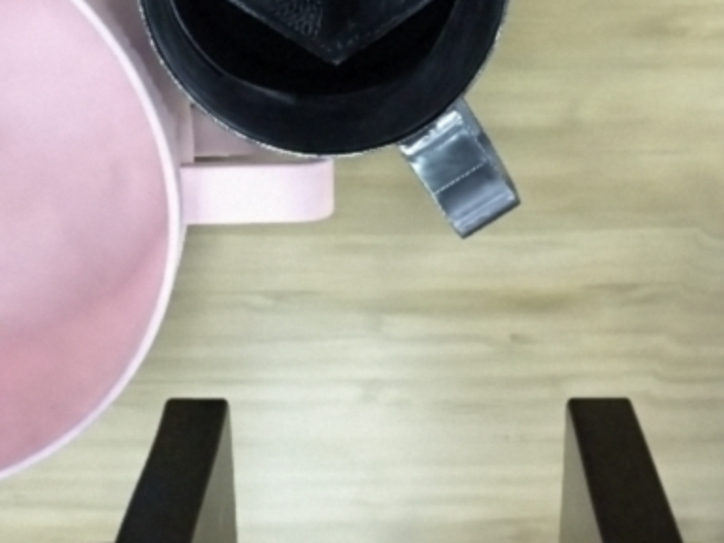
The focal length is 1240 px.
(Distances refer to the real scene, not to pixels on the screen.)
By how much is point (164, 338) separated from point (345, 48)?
3.73 inches

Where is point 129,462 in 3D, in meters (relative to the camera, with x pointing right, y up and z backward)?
(-0.066, -0.054, -0.352)

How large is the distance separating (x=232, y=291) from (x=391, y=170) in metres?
0.054

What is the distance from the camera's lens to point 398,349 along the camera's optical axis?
0.342 metres

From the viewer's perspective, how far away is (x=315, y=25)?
30.3 centimetres

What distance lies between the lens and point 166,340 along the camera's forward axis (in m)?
0.339

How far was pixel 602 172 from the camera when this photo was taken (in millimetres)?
325

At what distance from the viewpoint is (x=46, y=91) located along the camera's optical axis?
0.309 metres

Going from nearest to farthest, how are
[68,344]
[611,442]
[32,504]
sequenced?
[611,442] → [68,344] → [32,504]

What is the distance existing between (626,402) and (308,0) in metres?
0.187

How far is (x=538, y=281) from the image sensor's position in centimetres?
33.6

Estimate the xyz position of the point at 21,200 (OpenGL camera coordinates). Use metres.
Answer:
(-0.087, 0.018, -0.320)

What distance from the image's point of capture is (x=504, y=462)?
356mm

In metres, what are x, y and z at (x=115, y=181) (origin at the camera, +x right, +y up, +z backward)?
(-0.063, 0.023, -0.318)

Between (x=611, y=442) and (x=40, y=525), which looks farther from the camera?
(x=40, y=525)

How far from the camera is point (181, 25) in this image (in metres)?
0.267

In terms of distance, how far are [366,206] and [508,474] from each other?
9.1cm

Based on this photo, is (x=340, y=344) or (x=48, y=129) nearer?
(x=48, y=129)

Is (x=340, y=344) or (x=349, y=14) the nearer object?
(x=349, y=14)

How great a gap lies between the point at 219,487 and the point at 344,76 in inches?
7.62

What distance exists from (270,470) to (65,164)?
10.5 centimetres

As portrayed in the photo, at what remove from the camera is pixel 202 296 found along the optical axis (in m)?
0.335

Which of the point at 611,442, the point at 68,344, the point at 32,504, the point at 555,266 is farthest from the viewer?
the point at 32,504
